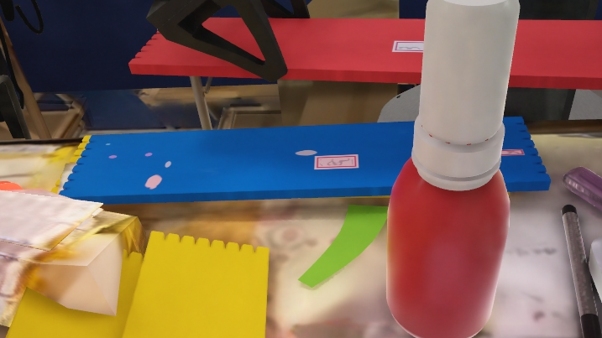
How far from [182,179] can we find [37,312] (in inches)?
5.46

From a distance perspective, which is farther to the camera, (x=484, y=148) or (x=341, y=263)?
(x=341, y=263)

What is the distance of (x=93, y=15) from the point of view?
1.886 meters

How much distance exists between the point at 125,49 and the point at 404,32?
173.8cm

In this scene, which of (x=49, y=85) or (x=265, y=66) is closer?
(x=265, y=66)

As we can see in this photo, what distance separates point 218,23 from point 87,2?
1622mm

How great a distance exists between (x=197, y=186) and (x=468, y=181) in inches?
8.24

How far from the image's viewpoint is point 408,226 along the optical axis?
0.872ft

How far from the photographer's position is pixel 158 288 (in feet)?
1.059

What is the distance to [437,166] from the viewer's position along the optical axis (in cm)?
24.2

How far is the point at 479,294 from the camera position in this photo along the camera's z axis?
0.929 ft

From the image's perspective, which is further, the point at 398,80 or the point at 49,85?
the point at 49,85

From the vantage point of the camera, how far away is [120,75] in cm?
202.7

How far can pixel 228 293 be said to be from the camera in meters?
0.331

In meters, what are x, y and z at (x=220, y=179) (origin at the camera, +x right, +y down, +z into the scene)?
(-0.057, 0.008, 0.399)

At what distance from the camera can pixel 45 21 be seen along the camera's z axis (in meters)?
1.913

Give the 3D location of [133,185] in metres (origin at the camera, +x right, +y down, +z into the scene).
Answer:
(-0.119, 0.012, 0.402)
